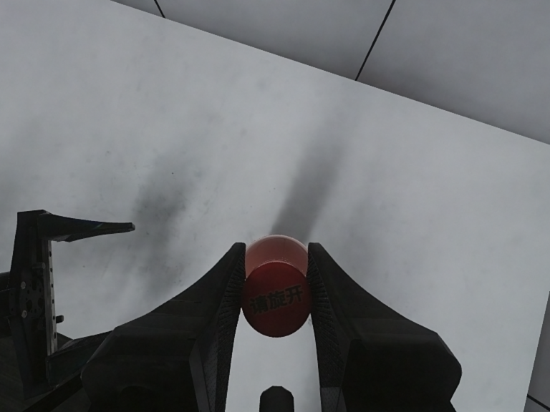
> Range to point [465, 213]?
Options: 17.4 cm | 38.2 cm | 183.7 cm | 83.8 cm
38.2 cm
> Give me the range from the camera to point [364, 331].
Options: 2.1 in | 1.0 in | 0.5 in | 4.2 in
2.1 in
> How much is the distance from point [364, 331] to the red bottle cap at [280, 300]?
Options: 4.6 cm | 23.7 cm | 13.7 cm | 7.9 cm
4.6 cm
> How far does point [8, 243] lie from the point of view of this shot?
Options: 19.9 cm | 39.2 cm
39.2 cm
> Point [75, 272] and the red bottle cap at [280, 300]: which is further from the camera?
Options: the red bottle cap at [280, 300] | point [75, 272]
point [75, 272]
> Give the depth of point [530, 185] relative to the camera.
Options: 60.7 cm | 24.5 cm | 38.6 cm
38.6 cm
